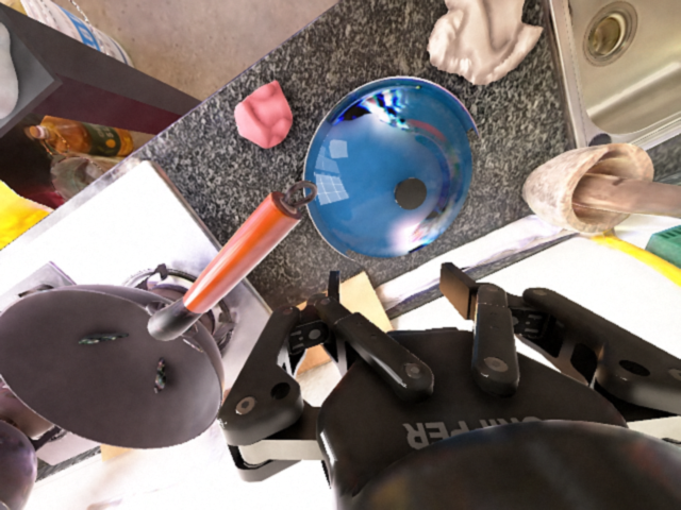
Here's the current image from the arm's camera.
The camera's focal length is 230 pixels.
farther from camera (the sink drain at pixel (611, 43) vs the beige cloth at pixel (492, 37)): the sink drain
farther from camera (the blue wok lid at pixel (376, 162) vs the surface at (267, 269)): the surface at (267, 269)
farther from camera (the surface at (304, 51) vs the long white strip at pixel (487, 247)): the long white strip at pixel (487, 247)
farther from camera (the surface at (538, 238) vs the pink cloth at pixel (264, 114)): the surface at (538, 238)
